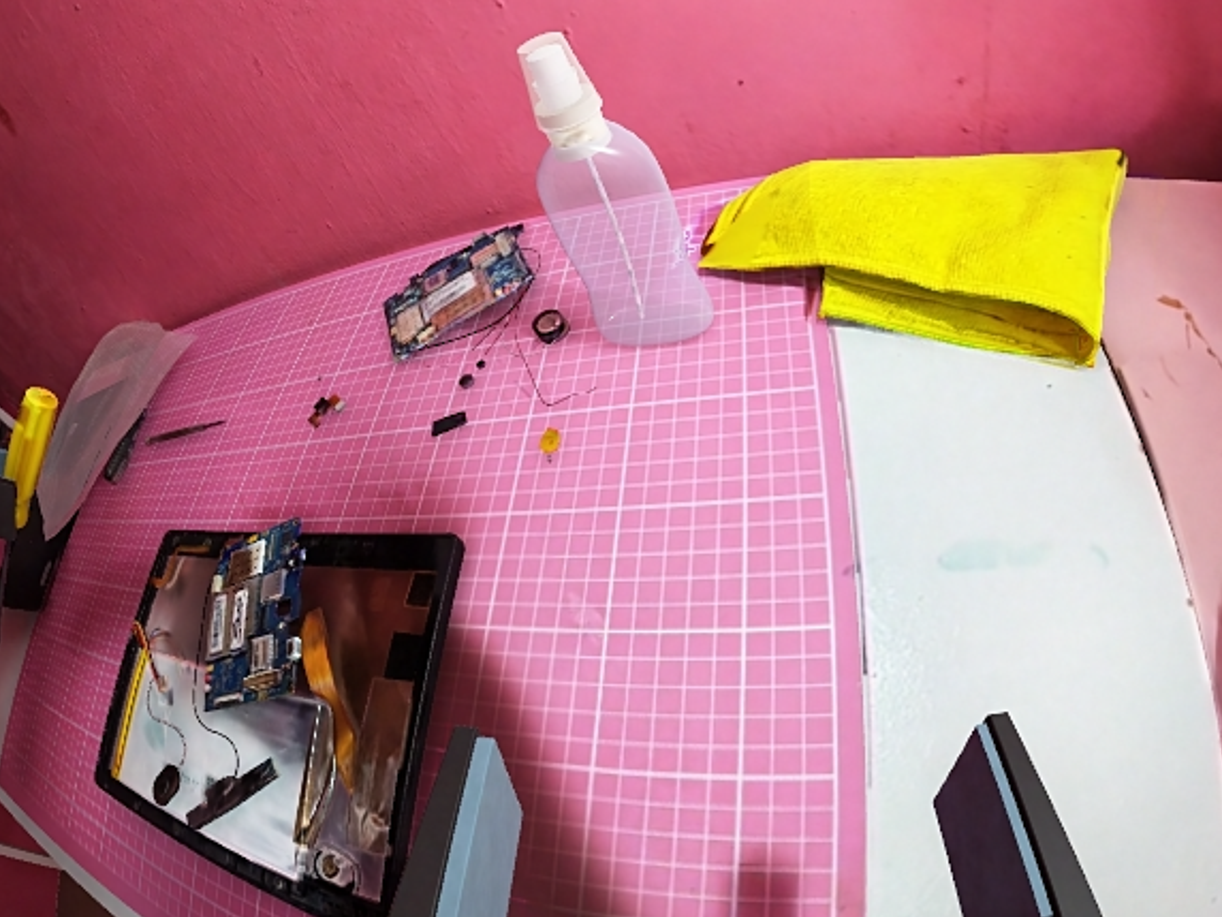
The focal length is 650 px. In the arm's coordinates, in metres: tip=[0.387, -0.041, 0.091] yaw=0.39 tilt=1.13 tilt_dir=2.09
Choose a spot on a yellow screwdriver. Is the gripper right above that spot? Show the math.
Yellow screwdriver: pixel (26, 467)
Going straight down, the gripper lands at: (786, 799)
Error right in the picture ≈ -0.296 m
Error up in the picture ≈ 0.085 m
Picture right, in the arm's axes = (cos(yaw), sin(yaw)) = (cos(0.39), sin(0.39)) = (0.925, 0.380)
Picture up, in the arm's axes = (-sin(yaw), cos(yaw)) = (-0.380, 0.925)
Move = error right × picture right + error up × picture up = -0.296 × (0.925, 0.380) + 0.085 × (-0.380, 0.925) = (-0.306, -0.034) m
Goal = tip + move = (0.387, -0.041) + (-0.306, -0.034) = (0.081, -0.075) m
Distance to move = √((-0.306)² + (-0.034)²) = 0.308 m
Lined up (within 0.02 m)? 0.308 ≥ 0.02, so no
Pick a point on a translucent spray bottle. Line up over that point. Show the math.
Translucent spray bottle: pixel (646, 302)
Going straight down, the gripper lands at: (786, 799)
Error right in the picture ≈ -0.041 m
Error up in the picture ≈ 0.193 m
Picture right, in the arm's axes = (cos(yaw), sin(yaw)) = (cos(0.39), sin(0.39)) = (0.925, 0.380)
Picture up, in the arm's axes = (-sin(yaw), cos(yaw)) = (-0.380, 0.925)
Move = error right × picture right + error up × picture up = -0.041 × (0.925, 0.380) + 0.193 × (-0.380, 0.925) = (-0.111, 0.163) m
Goal = tip + move = (0.387, -0.041) + (-0.111, 0.163) = (0.276, 0.122) m
Distance to move = √((-0.111)² + 0.163²) = 0.197 m
Lined up to begin with (within 0.02 m)? 0.197 ≥ 0.02, so no
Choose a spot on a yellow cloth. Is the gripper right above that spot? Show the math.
Yellow cloth: pixel (930, 231)
Going straight down, the gripper lands at: (786, 799)
Error right in the picture ≈ 0.087 m
Error up in the picture ≈ 0.214 m
Picture right, in the arm's axes = (cos(yaw), sin(yaw)) = (cos(0.39), sin(0.39)) = (0.925, 0.380)
Picture up, in the arm's axes = (-sin(yaw), cos(yaw)) = (-0.380, 0.925)
Move = error right × picture right + error up × picture up = 0.087 × (0.925, 0.380) + 0.214 × (-0.380, 0.925) = (-0.001, 0.231) m
Goal = tip + move = (0.387, -0.041) + (-0.001, 0.231) = (0.386, 0.190) m
Distance to move = √((-0.001)² + 0.231²) = 0.231 m
Lined up (within 0.02 m)? 0.231 ≥ 0.02, so no
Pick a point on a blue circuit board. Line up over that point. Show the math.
Blue circuit board: pixel (494, 268)
Going straight down, the gripper lands at: (786, 799)
Error right in the picture ≈ -0.144 m
Error up in the picture ≈ 0.279 m
Picture right, in the arm's axes = (cos(yaw), sin(yaw)) = (cos(0.39), sin(0.39)) = (0.925, 0.380)
Picture up, in the arm's axes = (-sin(yaw), cos(yaw)) = (-0.380, 0.925)
Move = error right × picture right + error up × picture up = -0.144 × (0.925, 0.380) + 0.279 × (-0.380, 0.925) = (-0.239, 0.203) m
Goal = tip + move = (0.387, -0.041) + (-0.239, 0.203) = (0.148, 0.162) m
Distance to move = √((-0.239)² + 0.203²) = 0.314 m
Lined up to begin with (within 0.02 m)? 0.314 ≥ 0.02, so no
